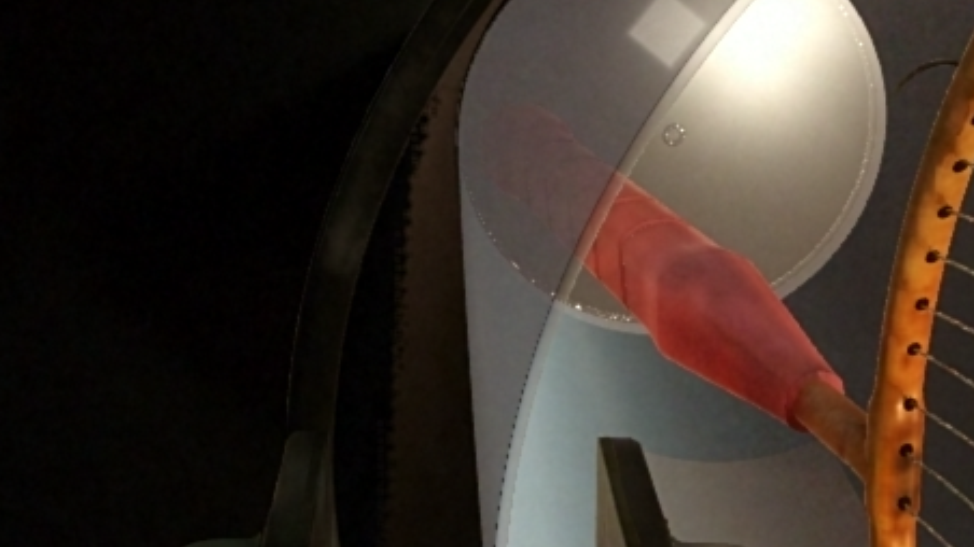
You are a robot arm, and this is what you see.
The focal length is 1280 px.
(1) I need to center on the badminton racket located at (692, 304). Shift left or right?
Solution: right
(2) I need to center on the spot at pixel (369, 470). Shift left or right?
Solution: left
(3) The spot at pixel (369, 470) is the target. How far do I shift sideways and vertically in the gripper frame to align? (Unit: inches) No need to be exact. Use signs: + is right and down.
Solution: [-1, 1]
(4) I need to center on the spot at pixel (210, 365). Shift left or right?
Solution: left
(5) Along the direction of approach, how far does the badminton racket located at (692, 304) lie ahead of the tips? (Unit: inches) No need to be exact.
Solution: 3
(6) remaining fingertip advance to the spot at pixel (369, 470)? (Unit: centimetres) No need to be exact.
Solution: 5
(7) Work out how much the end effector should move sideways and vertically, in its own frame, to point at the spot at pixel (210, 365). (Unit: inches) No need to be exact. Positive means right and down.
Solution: [-4, 4]
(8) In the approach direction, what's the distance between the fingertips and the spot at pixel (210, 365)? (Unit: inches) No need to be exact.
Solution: 11
